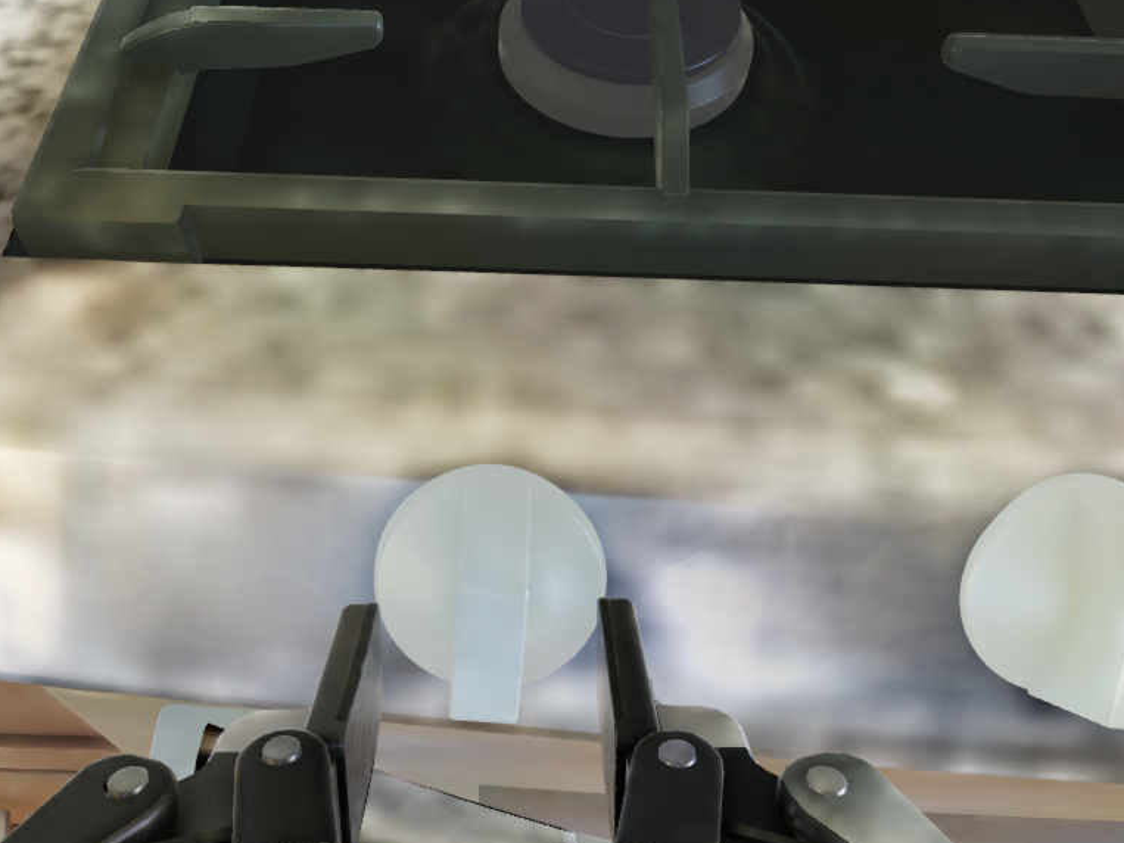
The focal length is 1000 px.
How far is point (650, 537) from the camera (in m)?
0.213
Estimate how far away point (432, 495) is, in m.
0.206
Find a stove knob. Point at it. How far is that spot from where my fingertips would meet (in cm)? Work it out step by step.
Where the fingertips would meet: pixel (488, 645), depth ≈ 17.9 cm
Stove knob: pixel (522, 557), depth ≈ 18.9 cm
Forward = object depth - fingertip depth = 18.9 - 17.9 = 1.0 cm
Right of the fingertips ≈ 0.6 cm
Down from the fingertips ≈ -1.4 cm
Distance = √(forward² + right² + down²) = √(1.0² + 0.6² + (-1.4)²) = 1.8 cm
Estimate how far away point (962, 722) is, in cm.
22.0
